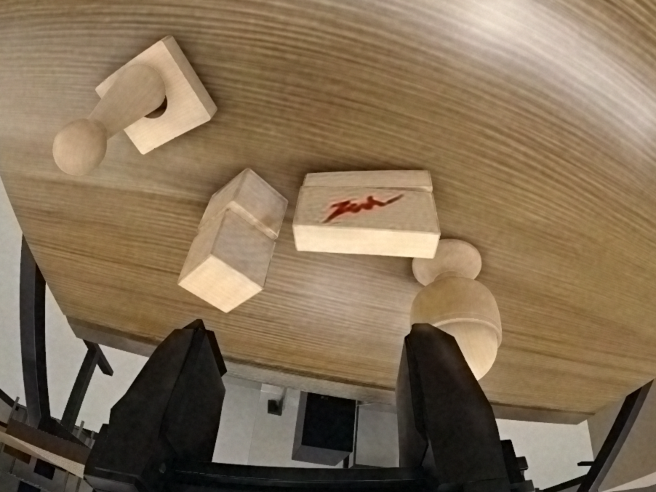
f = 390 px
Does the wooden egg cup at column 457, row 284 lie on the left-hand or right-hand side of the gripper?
Right
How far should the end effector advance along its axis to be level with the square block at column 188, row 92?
3.5 in
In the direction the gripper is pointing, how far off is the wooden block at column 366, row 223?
2.6 in
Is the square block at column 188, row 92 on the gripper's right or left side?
Left
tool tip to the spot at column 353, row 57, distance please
4.6 in
